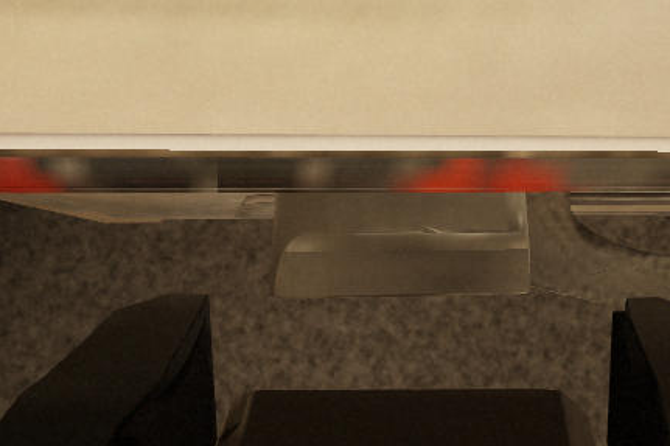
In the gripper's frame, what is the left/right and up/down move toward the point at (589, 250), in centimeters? right by 4 centimeters, down by 4 centimeters
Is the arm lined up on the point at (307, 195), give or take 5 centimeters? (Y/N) Y
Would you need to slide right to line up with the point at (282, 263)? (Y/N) N
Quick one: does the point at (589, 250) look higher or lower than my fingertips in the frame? higher
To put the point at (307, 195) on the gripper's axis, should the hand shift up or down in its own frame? up
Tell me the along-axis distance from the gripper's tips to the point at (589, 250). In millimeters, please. 104 millimeters
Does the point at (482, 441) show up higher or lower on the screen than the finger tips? lower
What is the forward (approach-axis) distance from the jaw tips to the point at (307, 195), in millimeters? 10 millimeters
